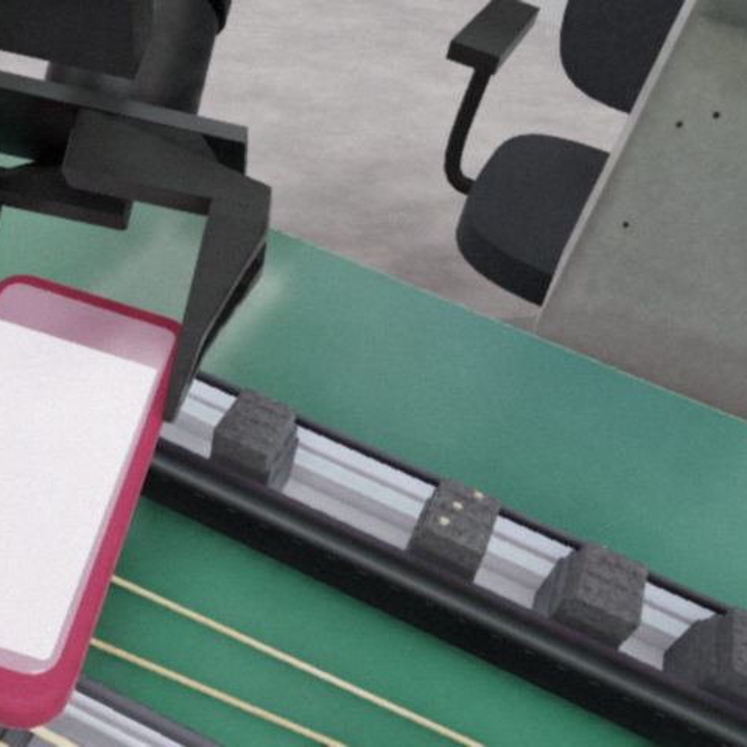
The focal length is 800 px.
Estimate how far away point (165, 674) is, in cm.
34.1
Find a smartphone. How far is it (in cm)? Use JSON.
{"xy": [11, 599], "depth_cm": 21.5}
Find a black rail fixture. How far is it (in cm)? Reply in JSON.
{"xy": [515, 565], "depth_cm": 40.5}
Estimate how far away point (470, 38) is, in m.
1.096
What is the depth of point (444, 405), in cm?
49.5
